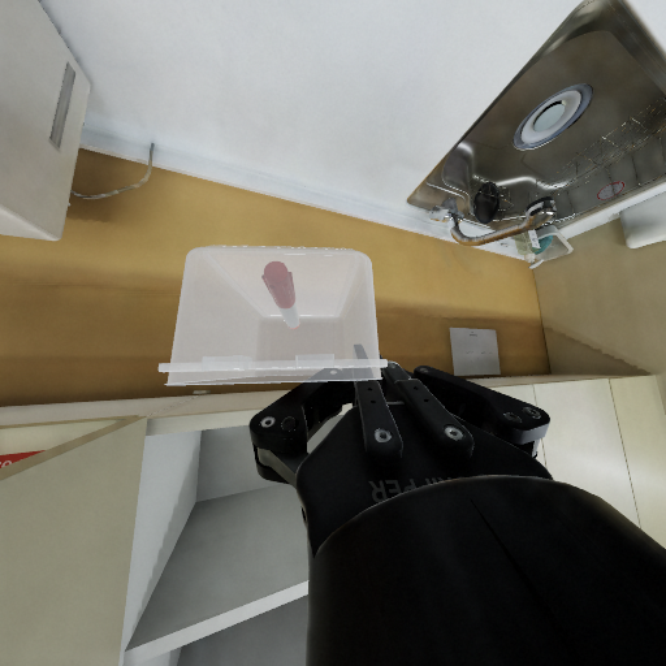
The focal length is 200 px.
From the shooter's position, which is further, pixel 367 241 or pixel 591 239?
pixel 591 239

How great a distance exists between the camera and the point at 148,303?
52.0 cm

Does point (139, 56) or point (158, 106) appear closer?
point (139, 56)

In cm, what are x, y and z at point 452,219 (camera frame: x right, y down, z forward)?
(46.2, -44.2, 76.8)

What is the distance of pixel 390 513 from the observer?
3.6cm

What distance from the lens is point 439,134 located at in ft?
1.782

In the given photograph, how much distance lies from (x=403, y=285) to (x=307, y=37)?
2.193 feet

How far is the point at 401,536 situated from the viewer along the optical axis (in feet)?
0.108

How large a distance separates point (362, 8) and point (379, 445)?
670 millimetres

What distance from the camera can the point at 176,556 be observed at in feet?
1.152

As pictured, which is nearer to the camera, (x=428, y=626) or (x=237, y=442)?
(x=428, y=626)

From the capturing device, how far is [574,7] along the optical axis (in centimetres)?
34.9

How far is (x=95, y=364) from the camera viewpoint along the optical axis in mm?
469

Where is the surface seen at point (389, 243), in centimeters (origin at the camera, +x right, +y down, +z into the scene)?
(23.6, -37.2, 82.5)

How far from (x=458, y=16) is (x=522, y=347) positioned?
119.6 centimetres

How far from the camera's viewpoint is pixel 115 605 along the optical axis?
0.203 metres

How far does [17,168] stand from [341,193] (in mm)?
716
